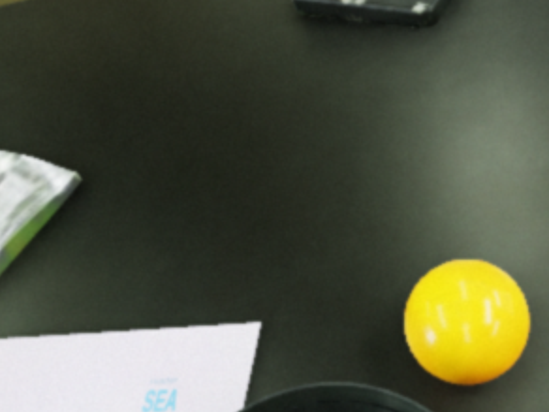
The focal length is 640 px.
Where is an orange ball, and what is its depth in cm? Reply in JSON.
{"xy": [455, 315], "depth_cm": 37.1}
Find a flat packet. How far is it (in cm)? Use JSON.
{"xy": [14, 204], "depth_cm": 58.0}
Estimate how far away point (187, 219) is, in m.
0.549
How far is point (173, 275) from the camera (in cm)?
51.4
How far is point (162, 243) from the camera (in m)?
0.538
